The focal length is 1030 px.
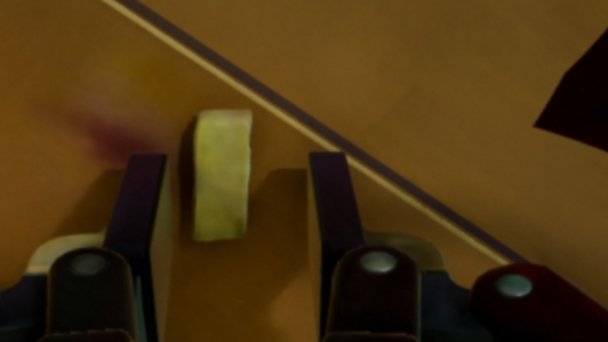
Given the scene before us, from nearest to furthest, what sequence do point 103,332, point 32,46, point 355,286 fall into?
1. point 103,332
2. point 355,286
3. point 32,46

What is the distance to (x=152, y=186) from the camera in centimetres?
17.2

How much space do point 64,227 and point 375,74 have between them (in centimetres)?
6.8

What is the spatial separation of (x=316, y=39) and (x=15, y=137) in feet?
0.195

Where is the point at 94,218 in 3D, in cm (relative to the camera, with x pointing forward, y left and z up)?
(20.1, 4.1, -0.9)

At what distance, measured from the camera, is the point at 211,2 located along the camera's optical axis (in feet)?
0.598

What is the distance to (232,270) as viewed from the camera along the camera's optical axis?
0.209m

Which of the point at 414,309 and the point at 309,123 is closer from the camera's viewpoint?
the point at 414,309

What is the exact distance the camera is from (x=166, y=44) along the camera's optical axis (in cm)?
18.5

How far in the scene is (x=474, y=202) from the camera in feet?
0.673

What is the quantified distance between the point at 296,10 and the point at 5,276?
80 millimetres

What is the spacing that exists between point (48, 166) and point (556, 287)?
10.0 centimetres

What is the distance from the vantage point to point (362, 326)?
0.134m

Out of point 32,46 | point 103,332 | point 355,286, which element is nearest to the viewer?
point 103,332

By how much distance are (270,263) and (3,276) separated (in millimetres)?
54

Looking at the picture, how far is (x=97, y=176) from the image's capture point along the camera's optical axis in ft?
0.646

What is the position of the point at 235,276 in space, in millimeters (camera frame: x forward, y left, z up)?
(210, 14, -21)

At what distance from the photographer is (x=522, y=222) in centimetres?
20.8

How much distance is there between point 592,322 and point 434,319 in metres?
0.021

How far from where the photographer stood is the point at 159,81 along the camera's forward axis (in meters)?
0.189

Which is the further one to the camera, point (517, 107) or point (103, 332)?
point (517, 107)

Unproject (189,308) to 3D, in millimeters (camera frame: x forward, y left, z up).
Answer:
(212, 24, -28)

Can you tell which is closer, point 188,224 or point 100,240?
point 100,240
